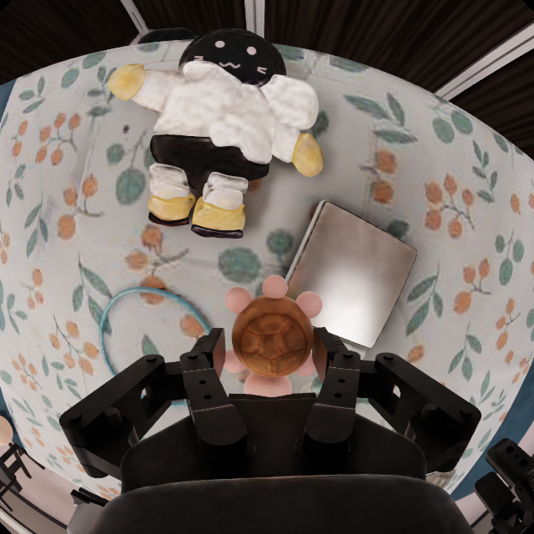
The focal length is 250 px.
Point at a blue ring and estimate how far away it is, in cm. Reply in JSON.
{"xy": [204, 325], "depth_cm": 21.6}
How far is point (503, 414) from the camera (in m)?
0.256
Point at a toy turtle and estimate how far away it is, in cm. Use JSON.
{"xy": [279, 319], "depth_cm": 13.4}
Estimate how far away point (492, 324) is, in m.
0.230
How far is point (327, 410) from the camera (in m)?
0.060
